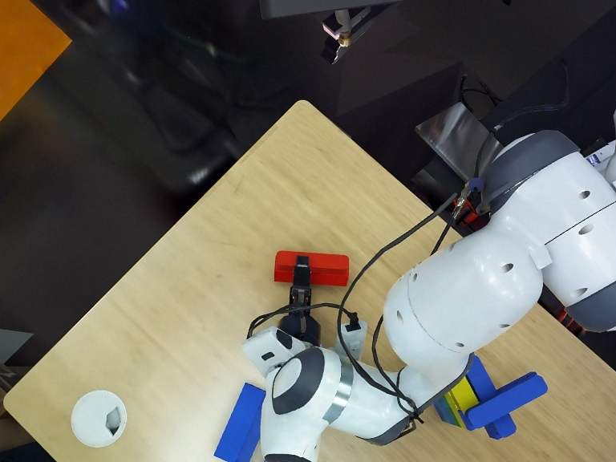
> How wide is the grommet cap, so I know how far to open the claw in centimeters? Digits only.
8.9
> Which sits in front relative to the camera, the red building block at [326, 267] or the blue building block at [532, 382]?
blue building block
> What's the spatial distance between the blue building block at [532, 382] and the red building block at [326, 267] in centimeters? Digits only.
37.0
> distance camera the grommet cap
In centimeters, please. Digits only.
114.2
